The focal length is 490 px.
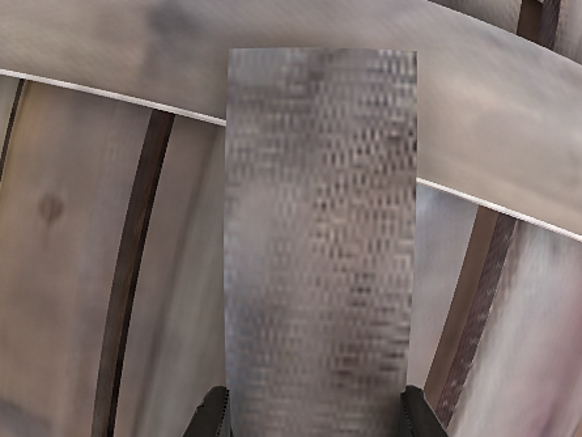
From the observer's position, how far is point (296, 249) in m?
0.10

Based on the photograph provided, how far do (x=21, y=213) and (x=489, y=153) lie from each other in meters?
0.16

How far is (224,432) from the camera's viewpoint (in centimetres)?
9.3

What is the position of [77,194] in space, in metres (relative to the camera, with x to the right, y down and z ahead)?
(-0.073, -0.009, 0.155)

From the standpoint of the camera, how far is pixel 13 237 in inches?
6.19

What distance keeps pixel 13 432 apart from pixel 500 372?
0.19 meters

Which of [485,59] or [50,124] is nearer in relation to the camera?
[485,59]

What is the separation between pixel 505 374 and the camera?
153 millimetres

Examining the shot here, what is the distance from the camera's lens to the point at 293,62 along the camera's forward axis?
3.90 inches

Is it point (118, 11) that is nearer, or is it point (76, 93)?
point (118, 11)

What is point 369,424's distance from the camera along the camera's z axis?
0.10 meters

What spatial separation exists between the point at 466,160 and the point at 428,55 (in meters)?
0.03

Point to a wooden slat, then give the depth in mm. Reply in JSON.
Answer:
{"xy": [340, 128], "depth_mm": 99}

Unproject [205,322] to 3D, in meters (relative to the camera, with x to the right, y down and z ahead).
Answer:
(-0.028, 0.034, 0.154)

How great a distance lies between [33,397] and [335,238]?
5.49 inches

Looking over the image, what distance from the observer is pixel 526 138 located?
5.03 inches

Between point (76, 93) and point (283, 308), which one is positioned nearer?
point (283, 308)

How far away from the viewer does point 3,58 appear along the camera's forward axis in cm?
13.2
